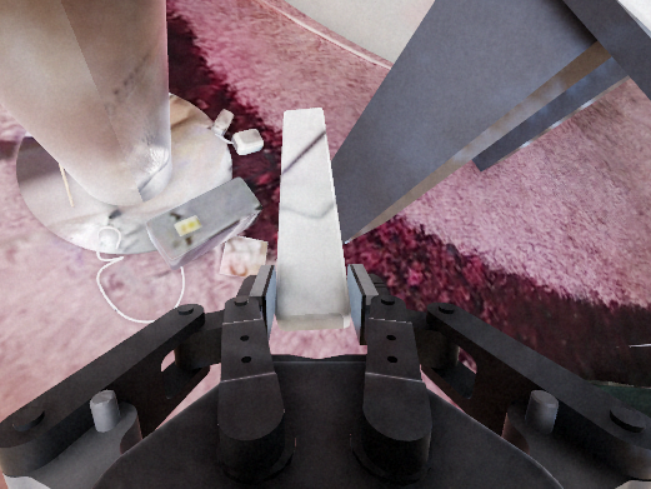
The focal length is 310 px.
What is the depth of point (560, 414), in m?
0.068
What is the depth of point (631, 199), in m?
1.091
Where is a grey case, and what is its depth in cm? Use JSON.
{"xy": [213, 210], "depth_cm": 56.8}
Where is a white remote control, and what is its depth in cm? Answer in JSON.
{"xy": [301, 203], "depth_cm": 19.7}
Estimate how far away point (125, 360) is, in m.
0.083
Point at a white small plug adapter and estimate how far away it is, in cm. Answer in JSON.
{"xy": [245, 139], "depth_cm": 70.4}
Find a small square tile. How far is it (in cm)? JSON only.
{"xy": [245, 260], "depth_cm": 62.5}
